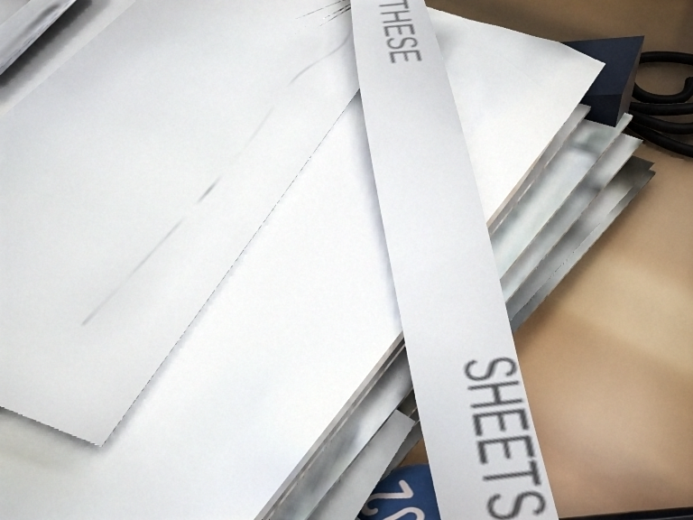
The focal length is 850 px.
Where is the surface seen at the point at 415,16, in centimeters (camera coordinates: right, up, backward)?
(2.0, 6.9, -24.3)

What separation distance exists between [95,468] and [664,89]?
0.220 metres

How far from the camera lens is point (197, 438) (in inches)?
6.49

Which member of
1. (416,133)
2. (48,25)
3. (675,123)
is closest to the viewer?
(416,133)

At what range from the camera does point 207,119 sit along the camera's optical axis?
227 millimetres

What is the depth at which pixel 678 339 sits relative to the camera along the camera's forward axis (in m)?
0.232

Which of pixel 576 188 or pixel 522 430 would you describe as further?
pixel 576 188

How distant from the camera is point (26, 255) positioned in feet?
0.632

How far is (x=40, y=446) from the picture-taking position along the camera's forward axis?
16.3 cm

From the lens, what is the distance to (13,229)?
0.198 metres

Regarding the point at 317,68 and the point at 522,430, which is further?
the point at 317,68

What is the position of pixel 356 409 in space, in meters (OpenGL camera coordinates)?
(0.002, -0.032, -0.185)

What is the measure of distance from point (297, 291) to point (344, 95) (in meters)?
0.069

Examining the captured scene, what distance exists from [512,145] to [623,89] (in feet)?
0.136

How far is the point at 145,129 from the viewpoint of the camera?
8.80 inches

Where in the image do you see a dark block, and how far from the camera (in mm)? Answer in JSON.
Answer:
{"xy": [624, 60], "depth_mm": 241}

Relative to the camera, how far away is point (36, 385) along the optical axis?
169 mm

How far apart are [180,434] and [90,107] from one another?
0.105 meters
